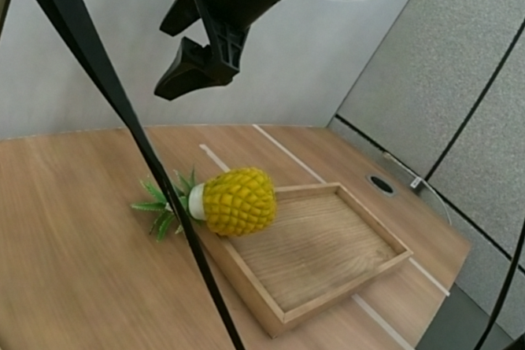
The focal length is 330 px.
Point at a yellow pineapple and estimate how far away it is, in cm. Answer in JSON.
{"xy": [227, 205], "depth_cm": 26.6}
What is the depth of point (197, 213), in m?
0.281
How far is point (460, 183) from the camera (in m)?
0.643
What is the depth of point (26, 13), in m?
0.211
